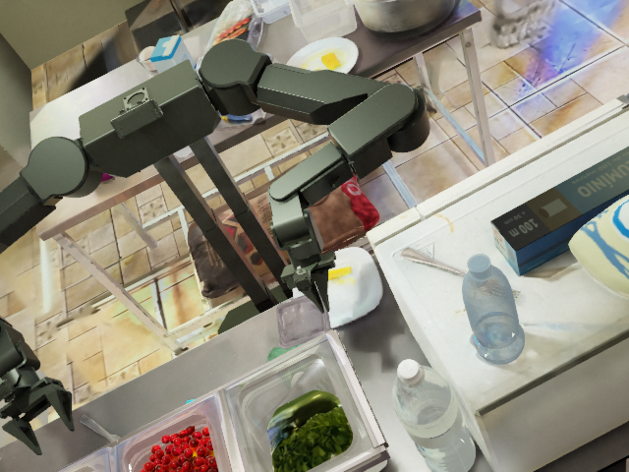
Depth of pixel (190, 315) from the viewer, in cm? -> 284 cm
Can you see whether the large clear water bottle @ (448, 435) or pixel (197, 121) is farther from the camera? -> pixel (197, 121)
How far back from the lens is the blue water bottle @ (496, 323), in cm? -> 84 cm
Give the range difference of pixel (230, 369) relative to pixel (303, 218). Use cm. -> 26 cm
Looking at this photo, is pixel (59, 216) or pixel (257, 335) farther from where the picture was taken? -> pixel (59, 216)
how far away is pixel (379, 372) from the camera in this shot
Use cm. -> 132 cm
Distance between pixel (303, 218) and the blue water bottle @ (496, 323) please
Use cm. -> 46 cm
